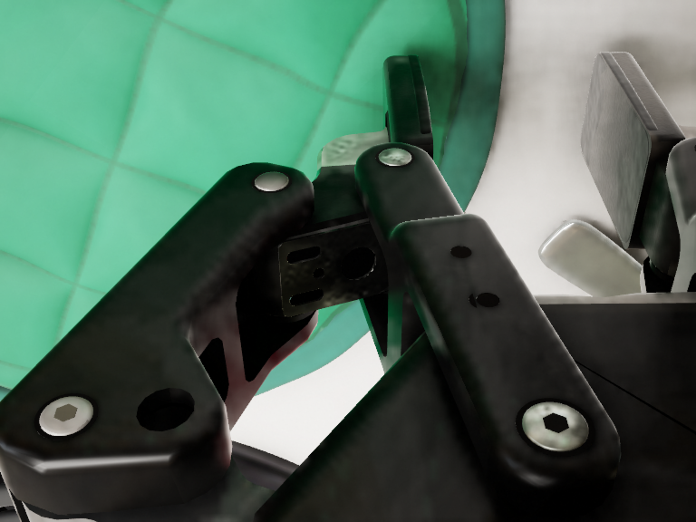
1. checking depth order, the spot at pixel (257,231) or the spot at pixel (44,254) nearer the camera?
spot at pixel (257,231)
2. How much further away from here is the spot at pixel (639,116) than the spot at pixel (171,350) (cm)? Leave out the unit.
4.7
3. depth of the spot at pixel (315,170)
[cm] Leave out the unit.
18.2
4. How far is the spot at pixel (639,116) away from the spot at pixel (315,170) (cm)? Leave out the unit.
7.1
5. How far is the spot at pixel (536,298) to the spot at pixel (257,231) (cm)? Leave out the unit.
3.7
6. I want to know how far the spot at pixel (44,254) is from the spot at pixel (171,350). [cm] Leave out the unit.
11.5
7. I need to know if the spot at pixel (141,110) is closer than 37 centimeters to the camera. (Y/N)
Y
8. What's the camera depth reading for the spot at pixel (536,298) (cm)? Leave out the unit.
10.3
